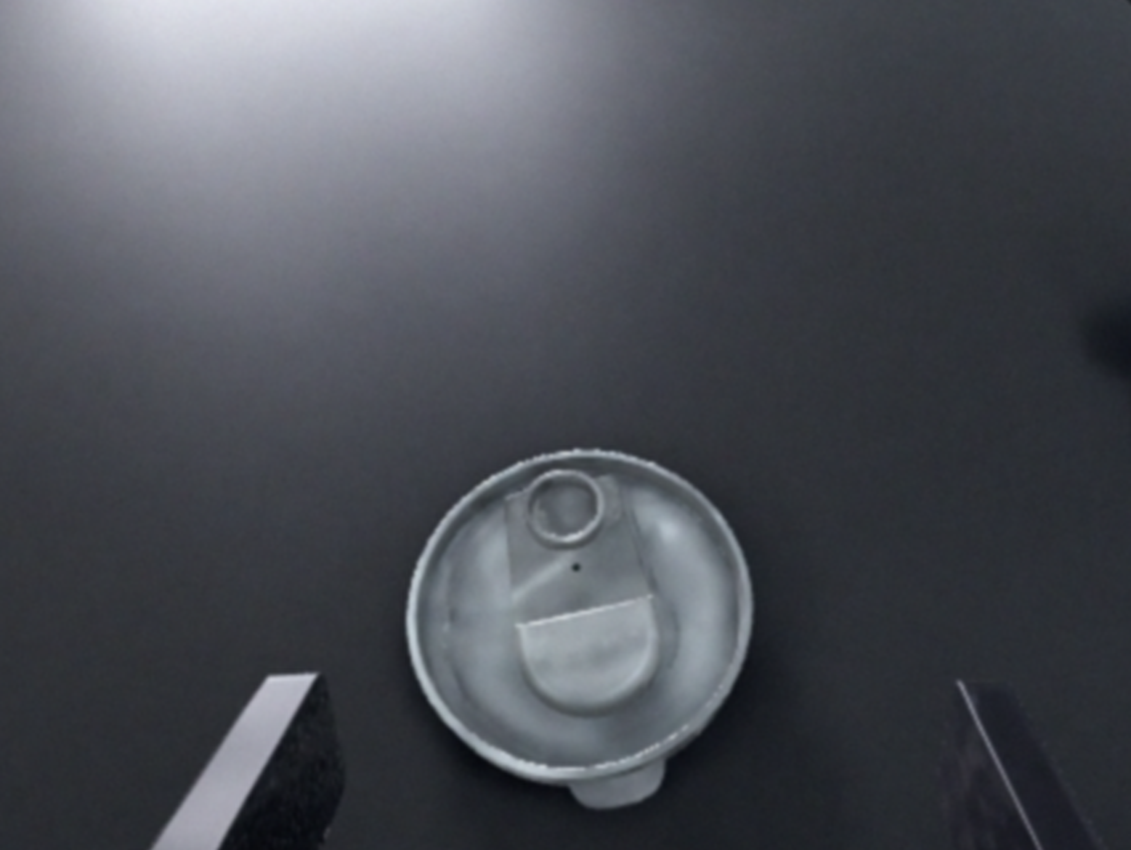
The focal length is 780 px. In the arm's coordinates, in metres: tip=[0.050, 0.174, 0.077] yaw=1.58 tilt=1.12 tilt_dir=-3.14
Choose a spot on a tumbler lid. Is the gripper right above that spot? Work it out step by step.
Tumbler lid: pixel (545, 654)
Spot straight below the gripper: (644, 803)
Offset right in the image ~ -0.025 m
Offset up in the image ~ 0.030 m
Image right, in the arm's axes = (cos(yaw), sin(yaw)) = (cos(1.58), sin(1.58)) = (-0.009, 1.000)
Image up, in the arm's axes = (-sin(yaw), cos(yaw)) = (-1.000, -0.009)
Move = offset right * image right + offset up * image up = -0.025 * (-0.009, 1.000) + 0.030 * (-1.000, -0.009) = (-0.030, -0.025) m
Goal = tip + move = (0.050, 0.174) + (-0.030, -0.025) = (0.020, 0.149) m
Distance to move = sqrt((-0.030)**2 + (-0.025)**2) = 0.039 m
Lined up (within 0.02 m)? 0.039 >= 0.02, so no
